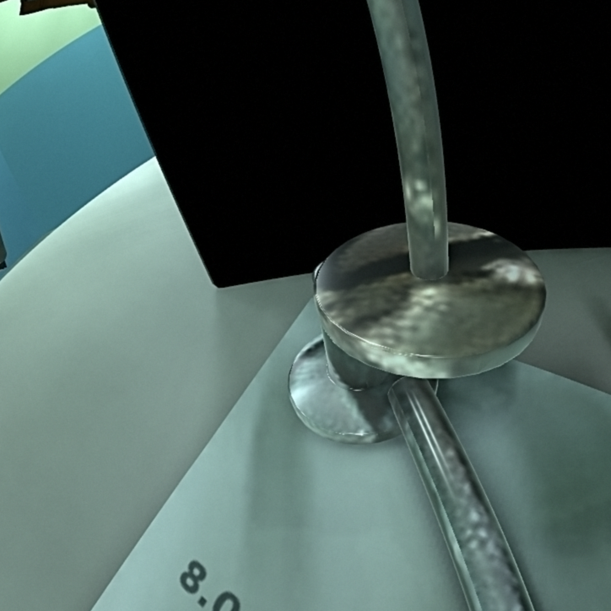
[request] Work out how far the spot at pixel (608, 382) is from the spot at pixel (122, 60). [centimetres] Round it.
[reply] 15 cm
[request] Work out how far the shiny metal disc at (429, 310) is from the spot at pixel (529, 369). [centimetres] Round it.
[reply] 5 cm
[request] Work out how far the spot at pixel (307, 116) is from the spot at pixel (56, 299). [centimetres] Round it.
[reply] 17 cm
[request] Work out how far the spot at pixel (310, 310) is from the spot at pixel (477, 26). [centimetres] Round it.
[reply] 10 cm
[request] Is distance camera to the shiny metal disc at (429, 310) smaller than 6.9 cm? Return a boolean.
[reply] True
